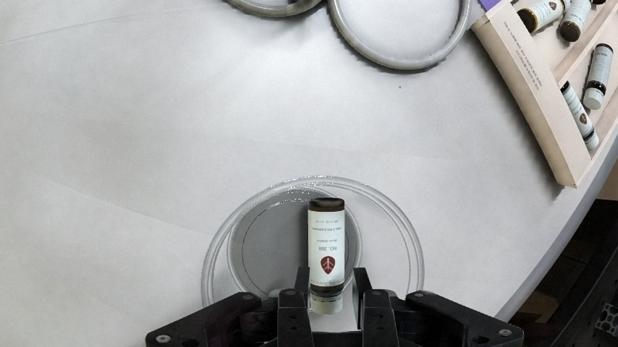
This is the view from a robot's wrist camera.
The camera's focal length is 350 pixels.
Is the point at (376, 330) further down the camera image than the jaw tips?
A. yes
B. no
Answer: A
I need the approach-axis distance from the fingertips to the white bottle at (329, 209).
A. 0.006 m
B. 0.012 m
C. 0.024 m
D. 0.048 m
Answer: C
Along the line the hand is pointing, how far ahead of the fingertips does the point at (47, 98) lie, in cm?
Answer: 0.6 cm
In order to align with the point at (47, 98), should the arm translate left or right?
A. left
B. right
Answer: A
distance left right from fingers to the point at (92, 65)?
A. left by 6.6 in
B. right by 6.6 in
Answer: A
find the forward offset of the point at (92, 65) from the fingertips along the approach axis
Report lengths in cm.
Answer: 1.5 cm
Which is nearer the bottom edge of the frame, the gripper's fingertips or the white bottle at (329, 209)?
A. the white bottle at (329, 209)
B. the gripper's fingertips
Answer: B
